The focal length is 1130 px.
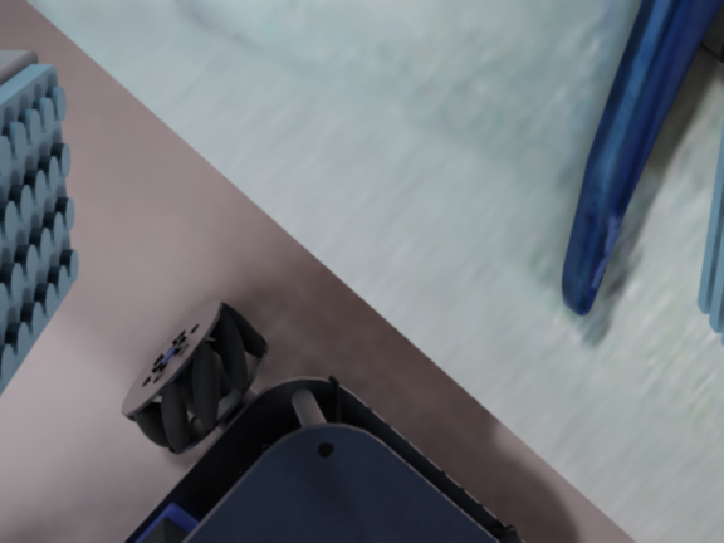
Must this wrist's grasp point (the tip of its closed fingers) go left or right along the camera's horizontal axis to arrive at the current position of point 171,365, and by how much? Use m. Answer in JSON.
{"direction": "left", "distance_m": 0.174}

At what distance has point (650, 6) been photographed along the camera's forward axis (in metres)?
0.38

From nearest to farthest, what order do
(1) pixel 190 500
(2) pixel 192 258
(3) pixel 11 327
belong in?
(3) pixel 11 327 → (1) pixel 190 500 → (2) pixel 192 258

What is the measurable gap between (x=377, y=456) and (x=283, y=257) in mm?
302

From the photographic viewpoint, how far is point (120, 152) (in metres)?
1.09

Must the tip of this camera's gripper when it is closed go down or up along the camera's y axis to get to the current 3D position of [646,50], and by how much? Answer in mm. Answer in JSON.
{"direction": "up", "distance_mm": 64}

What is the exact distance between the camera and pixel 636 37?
383mm

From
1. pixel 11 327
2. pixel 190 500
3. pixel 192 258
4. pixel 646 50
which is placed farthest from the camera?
pixel 192 258

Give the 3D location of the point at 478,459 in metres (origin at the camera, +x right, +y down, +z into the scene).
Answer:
(0.126, 0.204, 1.227)

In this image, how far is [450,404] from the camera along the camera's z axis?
1209mm

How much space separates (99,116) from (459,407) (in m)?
0.48

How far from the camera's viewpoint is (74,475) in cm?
114.7

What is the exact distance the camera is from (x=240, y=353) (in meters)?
1.01

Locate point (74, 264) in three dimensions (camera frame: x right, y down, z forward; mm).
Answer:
(-27, -1, 108)

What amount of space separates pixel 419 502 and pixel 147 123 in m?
0.45

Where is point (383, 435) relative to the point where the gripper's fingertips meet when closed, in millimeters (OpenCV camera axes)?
(17, 161, 939)

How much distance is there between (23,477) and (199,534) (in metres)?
0.32

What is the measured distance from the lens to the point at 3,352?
0.09m

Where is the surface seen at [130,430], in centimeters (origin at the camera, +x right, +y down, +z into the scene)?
(-23.5, 16.1, 114.9)

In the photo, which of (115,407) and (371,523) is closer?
(371,523)

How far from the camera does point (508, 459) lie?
1234mm

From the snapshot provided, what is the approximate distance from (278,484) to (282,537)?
0.147 feet

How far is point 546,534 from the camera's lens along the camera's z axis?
1260 mm

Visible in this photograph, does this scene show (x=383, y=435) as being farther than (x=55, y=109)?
Yes

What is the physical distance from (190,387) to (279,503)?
0.584 ft

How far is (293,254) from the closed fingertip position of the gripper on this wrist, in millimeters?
1039
